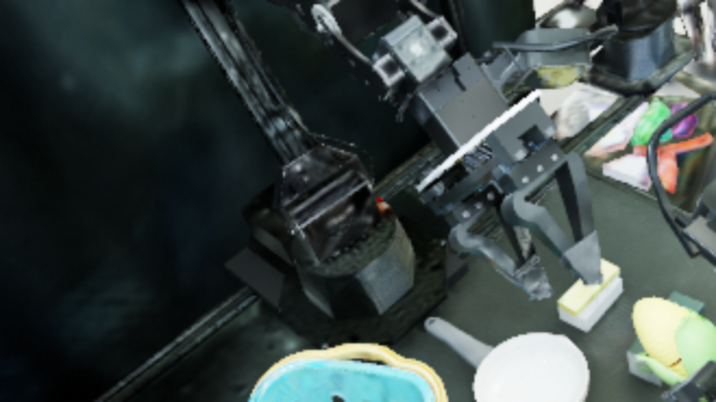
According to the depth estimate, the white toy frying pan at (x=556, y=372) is 0.79 meters from the camera.
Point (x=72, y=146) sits 0.86 meters from the camera.
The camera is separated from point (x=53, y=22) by 0.85 meters.
